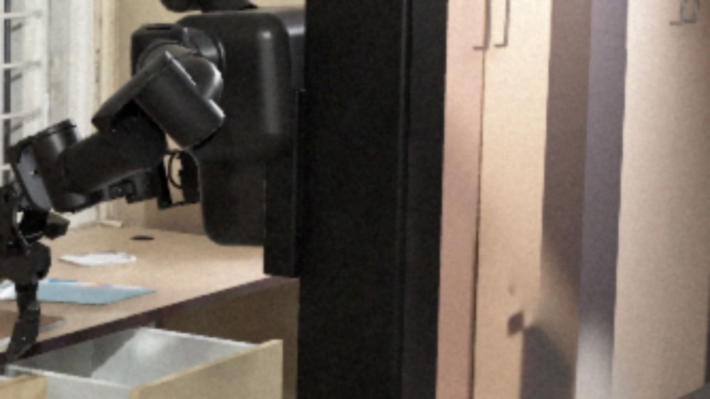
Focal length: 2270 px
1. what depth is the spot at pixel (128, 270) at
4.2 m.
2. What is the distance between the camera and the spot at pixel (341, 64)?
3.4 m.
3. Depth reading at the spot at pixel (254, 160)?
3.5 m.
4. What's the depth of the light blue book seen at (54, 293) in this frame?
3.9 m.
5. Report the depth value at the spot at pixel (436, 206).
3.5 m.
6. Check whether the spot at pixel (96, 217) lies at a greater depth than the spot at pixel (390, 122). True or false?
True.
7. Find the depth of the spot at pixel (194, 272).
4.2 m.
